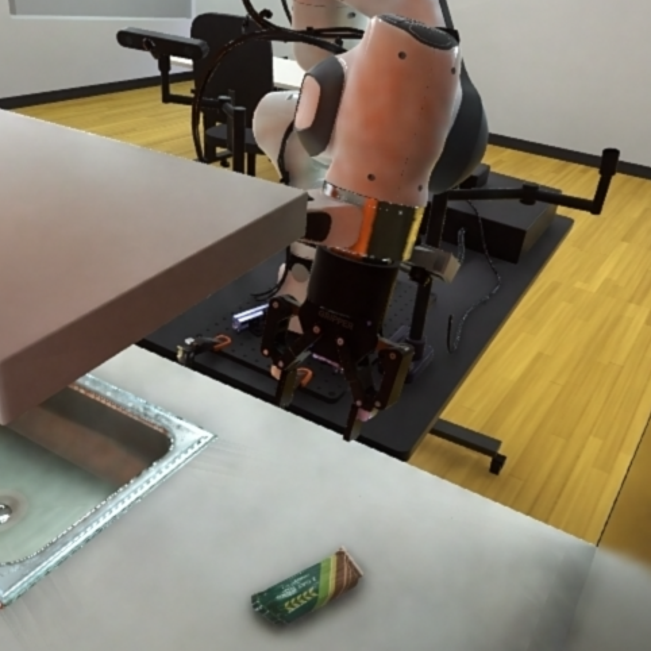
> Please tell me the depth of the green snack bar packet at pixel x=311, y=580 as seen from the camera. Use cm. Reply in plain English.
Measured from the camera, the green snack bar packet at pixel x=311, y=580 is 75.0 cm away.
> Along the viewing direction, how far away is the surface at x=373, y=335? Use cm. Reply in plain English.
From the lens, the surface at x=373, y=335 is about 58.7 cm away.
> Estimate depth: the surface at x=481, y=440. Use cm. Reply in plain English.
The photo places the surface at x=481, y=440 at a depth of 228.0 cm.
